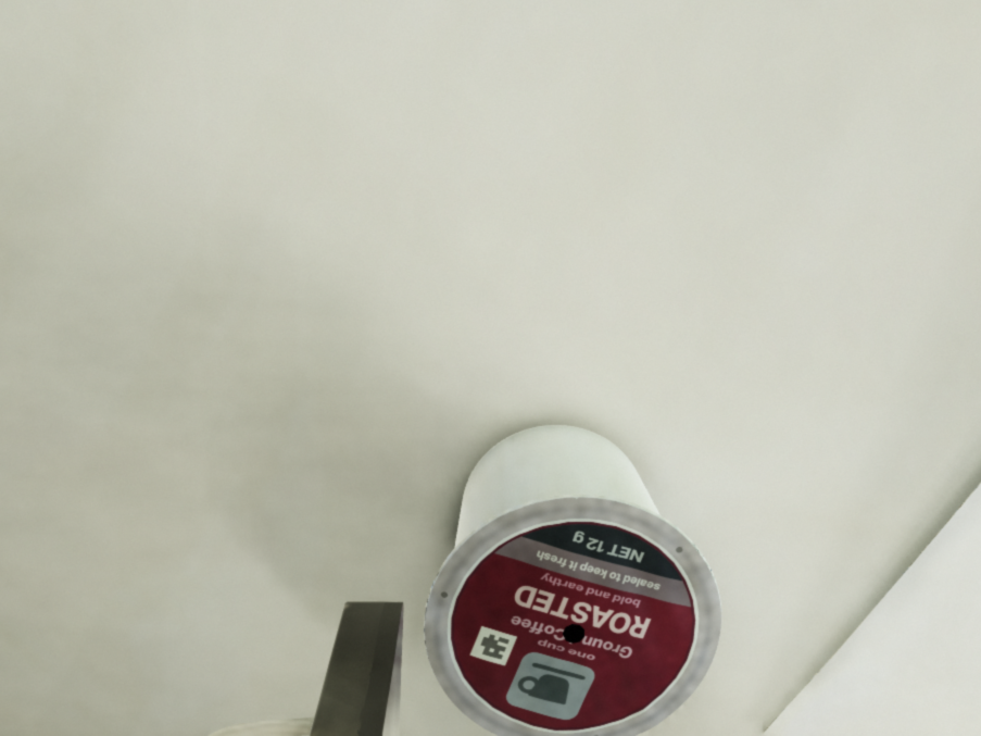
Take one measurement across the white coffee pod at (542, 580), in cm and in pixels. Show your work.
Real span ≈ 4.7 cm
Edges: (434, 580), (715, 580)
Apparent span = 715 - 434 = 281 px
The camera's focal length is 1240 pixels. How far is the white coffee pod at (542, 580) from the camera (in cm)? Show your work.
Depth = focal length × real span / apparent span = 1240 × 4.7 / 281 = 20.7 cm
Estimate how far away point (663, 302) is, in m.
0.238
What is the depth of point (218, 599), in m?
0.259
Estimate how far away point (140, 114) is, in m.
0.222
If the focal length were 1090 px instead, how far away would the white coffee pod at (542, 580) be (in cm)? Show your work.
Depth = focal length × real span / apparent span = 1090 × 4.7 / 281 = 18.2 cm
